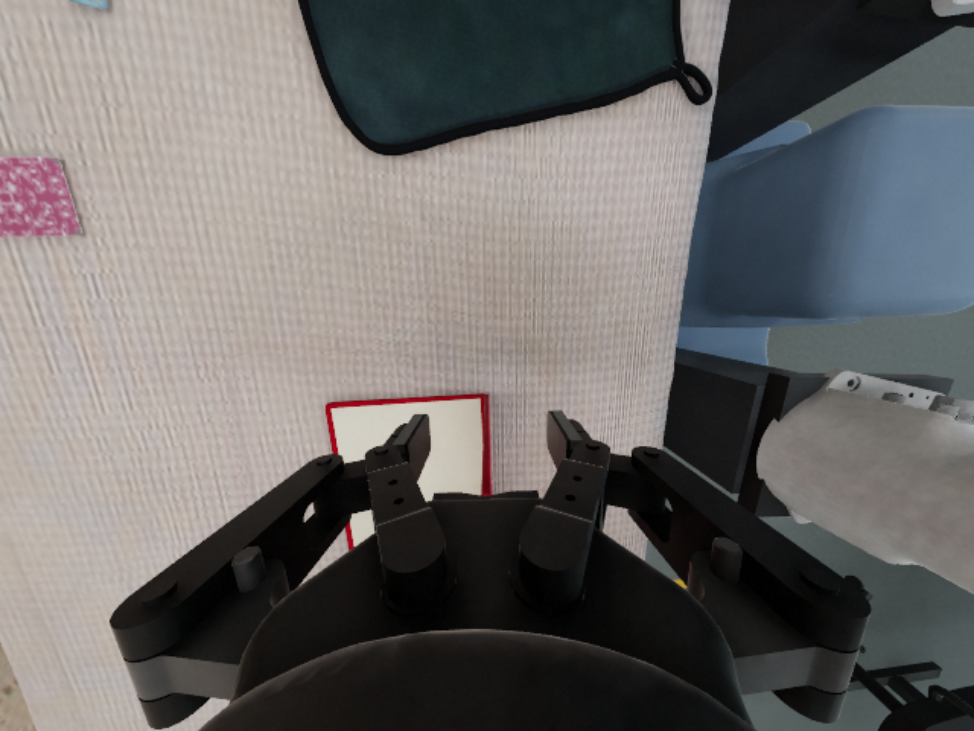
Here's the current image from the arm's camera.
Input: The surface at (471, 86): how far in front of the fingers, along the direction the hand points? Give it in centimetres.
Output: Approximately 13.7cm.
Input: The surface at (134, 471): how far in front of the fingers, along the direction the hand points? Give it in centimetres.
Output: Approximately 11.2cm.
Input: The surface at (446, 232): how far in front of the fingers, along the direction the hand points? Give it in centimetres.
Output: Approximately 14.0cm.
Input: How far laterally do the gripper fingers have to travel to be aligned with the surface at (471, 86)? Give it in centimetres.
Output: Left by 1.5cm.
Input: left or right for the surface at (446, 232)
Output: Left.
